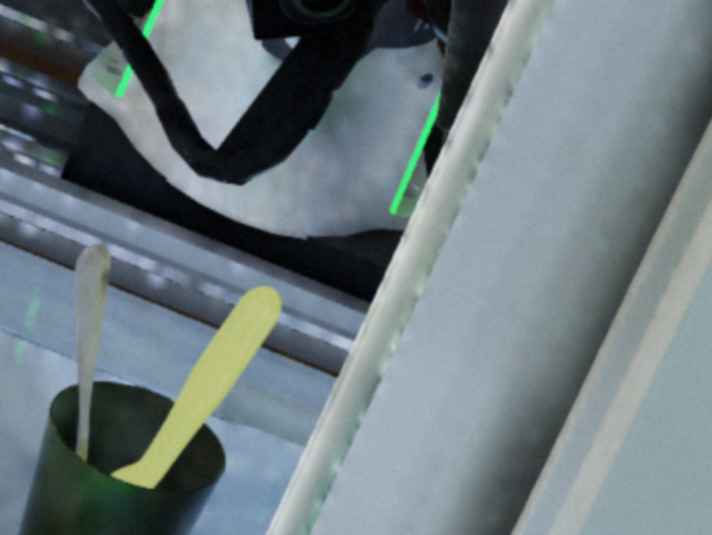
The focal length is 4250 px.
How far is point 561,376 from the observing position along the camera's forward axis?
3.317ft

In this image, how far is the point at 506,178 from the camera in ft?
3.249

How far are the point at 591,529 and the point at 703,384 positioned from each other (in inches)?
1.81

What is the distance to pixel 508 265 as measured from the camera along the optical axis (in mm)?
1000

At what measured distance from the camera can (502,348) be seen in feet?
3.314

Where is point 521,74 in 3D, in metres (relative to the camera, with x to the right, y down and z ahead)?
(0.038, -0.045, 0.978)

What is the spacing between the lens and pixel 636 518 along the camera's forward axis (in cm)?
97.0

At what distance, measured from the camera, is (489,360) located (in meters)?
1.012

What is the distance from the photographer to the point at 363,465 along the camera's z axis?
102.9cm

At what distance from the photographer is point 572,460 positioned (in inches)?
39.56

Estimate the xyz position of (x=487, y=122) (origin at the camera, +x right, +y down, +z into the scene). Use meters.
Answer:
(0.031, -0.034, 0.989)

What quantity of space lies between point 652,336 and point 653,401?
2.6 cm

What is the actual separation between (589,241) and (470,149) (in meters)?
0.035

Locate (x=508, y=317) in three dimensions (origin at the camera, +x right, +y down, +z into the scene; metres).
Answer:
(0.036, 0.012, 1.006)

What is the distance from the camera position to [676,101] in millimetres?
976
